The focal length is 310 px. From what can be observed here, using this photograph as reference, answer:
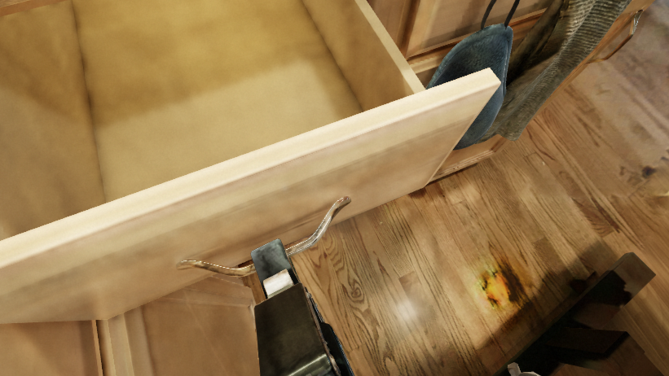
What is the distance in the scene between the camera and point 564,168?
43.44 inches

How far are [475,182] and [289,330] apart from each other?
1.090m

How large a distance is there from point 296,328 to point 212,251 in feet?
0.347

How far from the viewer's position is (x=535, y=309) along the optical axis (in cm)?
92.5

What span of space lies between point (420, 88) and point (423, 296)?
86.6 centimetres

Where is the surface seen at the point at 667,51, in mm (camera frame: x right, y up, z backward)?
(1476, 605, -1315)

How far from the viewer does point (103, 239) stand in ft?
0.490

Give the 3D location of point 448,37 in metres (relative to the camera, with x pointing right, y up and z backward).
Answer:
(0.138, 0.182, -0.367)

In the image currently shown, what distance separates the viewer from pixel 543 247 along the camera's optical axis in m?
0.996

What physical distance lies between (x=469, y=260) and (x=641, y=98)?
3.438 feet

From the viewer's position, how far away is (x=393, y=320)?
36.19 inches

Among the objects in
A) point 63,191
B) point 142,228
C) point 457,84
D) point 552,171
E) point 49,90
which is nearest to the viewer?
point 142,228

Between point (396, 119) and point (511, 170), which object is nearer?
point (396, 119)

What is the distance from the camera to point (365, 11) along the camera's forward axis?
23.6cm

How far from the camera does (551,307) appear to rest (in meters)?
0.927

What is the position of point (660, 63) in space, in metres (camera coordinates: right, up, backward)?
(1.416, 0.544, -1.290)

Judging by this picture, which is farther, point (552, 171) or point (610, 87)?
point (610, 87)

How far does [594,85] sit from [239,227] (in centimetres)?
161.4

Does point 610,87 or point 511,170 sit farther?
point 610,87

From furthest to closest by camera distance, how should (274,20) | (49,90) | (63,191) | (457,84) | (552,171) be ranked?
(552,171)
(274,20)
(49,90)
(63,191)
(457,84)

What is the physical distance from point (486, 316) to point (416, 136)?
94.5 cm

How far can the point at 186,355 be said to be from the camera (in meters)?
0.395

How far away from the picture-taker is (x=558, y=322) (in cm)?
82.5
